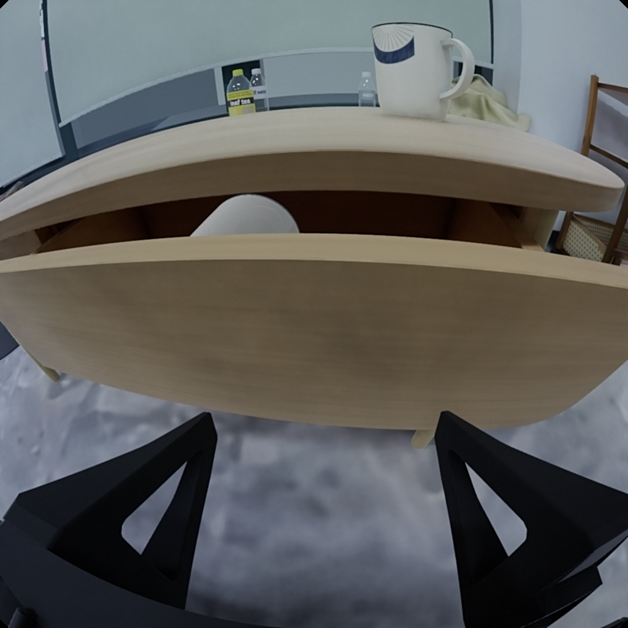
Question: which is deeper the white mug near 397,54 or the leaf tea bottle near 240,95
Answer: The leaf tea bottle.

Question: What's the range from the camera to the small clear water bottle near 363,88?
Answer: 79.2 centimetres.

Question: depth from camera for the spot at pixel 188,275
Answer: 8.6 centimetres.

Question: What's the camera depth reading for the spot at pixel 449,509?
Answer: 8.1 centimetres.

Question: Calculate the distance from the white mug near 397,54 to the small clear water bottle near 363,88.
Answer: 79.9 centimetres.

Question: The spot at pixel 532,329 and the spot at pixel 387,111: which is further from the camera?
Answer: The spot at pixel 387,111.

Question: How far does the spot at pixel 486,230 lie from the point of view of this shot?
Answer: 16.5 centimetres.

